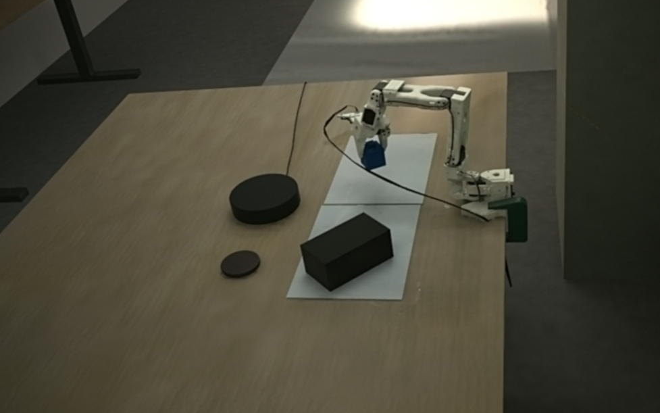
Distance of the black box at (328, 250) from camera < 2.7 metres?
Yes

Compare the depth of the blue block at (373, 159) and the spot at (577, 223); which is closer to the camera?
The blue block at (373, 159)

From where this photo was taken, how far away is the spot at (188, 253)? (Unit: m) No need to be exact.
About 1.6 metres

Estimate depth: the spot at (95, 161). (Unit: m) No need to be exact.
About 2.0 metres

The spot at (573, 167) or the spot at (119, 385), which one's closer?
The spot at (119, 385)

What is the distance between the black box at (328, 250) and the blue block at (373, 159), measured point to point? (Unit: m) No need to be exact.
About 0.3 metres

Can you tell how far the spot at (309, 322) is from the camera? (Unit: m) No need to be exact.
About 1.3 metres

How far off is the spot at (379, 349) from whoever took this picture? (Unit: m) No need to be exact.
About 1.3 metres

